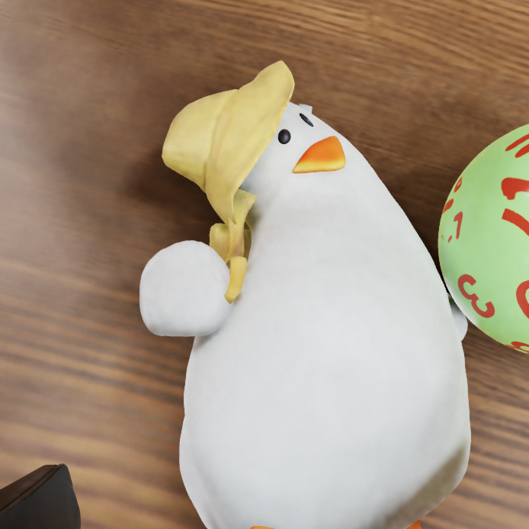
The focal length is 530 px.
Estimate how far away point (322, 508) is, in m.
0.10
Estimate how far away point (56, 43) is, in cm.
20.5
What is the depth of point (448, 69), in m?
0.20
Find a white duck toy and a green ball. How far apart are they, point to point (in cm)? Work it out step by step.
White duck toy: pixel (302, 422), depth ≈ 9.3 cm
Green ball: pixel (521, 248), depth ≈ 12.3 cm
Gap across the image ≈ 6.0 cm
Depth gap = 12.3 - 9.3 = 3.0 cm
Straight-line distance = sqrt(gap across the image^2 + depth gap^2) = sqrt(6.0^2 + 3.0^2) = 6.7 cm
